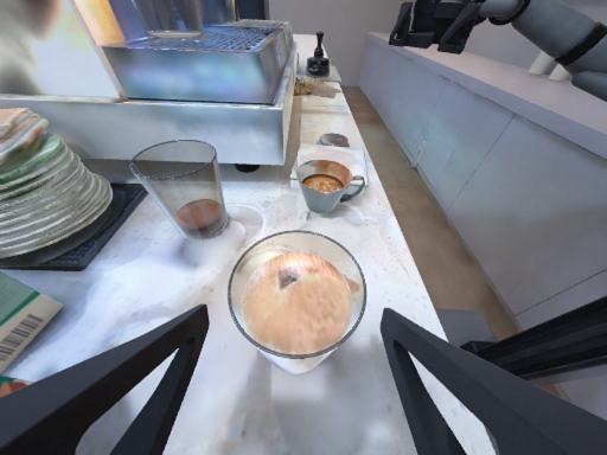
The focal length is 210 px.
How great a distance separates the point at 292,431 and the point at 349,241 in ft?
0.61

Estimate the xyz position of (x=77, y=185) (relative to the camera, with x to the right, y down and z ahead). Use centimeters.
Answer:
(-25.3, -4.7, 23.7)

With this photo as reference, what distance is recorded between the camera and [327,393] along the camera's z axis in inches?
6.30

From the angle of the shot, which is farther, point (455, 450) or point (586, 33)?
point (586, 33)

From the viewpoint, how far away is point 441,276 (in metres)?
1.24

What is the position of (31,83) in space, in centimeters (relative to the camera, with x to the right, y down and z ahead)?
(-31.5, -16.7, 24.4)

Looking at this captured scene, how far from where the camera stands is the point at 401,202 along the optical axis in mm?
1706

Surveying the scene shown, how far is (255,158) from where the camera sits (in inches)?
11.88

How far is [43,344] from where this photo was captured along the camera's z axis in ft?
0.58

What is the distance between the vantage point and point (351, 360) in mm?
176

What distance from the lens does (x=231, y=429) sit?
0.14m

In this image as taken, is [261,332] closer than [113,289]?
Yes

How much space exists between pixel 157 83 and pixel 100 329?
0.26 meters

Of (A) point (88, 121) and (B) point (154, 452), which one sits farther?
(A) point (88, 121)

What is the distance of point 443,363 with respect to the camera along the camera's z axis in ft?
0.21

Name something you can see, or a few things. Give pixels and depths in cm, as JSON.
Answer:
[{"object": "small steel espresso pitcher", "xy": [317, 192], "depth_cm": 25.1}, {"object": "brown rag", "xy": [320, 87], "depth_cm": 75.4}, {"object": "coffee glass", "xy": [302, 275], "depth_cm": 14.5}]

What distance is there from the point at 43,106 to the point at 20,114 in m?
0.04

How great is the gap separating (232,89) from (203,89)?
1.38 inches
